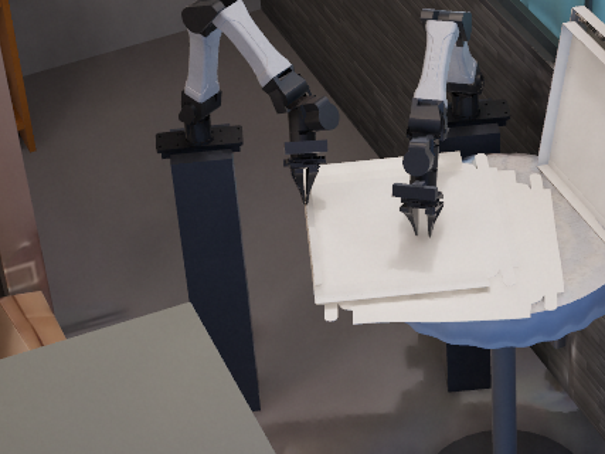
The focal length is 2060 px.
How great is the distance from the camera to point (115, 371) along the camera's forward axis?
3382 mm

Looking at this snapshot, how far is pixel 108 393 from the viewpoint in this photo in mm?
3339

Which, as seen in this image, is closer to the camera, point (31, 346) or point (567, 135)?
point (567, 135)

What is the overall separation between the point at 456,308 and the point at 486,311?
0.200ft

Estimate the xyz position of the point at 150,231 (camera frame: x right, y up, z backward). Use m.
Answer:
(-0.424, -0.014, -5.748)

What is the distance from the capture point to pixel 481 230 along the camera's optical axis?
4366 mm

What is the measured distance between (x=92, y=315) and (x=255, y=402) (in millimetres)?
605

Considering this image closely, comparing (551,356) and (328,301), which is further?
(551,356)

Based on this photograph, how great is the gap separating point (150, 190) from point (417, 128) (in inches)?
70.62

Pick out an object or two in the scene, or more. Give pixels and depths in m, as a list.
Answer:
- white tray (585, 95): 4.352 m

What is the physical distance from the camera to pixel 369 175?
455.1 centimetres

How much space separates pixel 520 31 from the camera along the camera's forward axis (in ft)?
15.638

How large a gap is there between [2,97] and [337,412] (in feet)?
3.758

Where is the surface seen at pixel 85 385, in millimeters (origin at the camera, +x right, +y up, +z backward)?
(-354, -258, -3359)

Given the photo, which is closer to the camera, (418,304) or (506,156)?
(418,304)

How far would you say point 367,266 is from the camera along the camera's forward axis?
4.299m

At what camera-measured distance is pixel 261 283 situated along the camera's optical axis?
5.535 metres

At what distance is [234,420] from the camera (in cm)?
326.7
